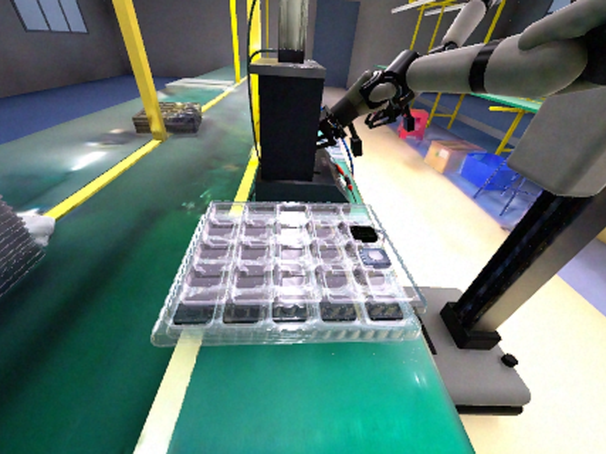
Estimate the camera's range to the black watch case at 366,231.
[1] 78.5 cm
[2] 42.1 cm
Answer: 2
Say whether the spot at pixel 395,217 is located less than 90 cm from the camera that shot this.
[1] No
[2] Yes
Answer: 1
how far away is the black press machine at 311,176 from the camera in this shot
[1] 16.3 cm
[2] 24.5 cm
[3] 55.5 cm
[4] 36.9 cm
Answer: 3
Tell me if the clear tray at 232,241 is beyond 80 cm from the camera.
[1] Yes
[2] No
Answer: 2
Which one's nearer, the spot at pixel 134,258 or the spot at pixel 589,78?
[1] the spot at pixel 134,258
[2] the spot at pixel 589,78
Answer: 2
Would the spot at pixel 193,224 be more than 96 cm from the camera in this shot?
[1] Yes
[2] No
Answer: 2
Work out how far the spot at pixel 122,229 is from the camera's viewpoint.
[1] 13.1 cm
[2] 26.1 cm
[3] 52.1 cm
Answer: 3
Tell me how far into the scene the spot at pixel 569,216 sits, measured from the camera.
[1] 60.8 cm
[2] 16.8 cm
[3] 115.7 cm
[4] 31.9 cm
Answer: 1
